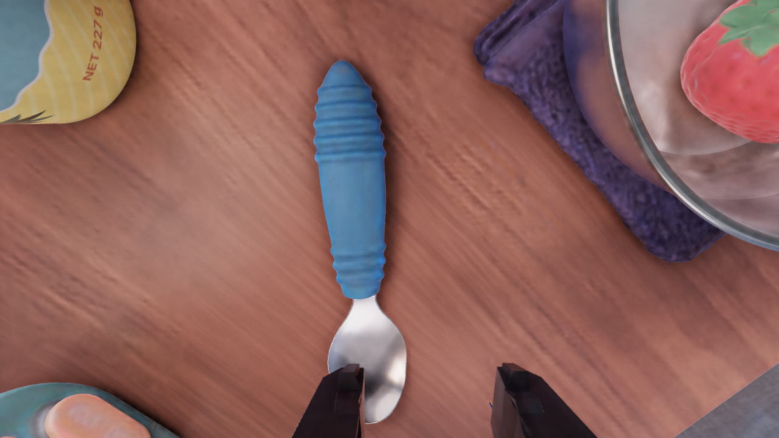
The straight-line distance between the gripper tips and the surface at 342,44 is 12 cm.
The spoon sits 6 cm from the gripper's fingertips.
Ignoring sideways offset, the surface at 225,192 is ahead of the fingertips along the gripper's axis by 4 cm.
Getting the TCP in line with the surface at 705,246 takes 10 cm right and 4 cm up.
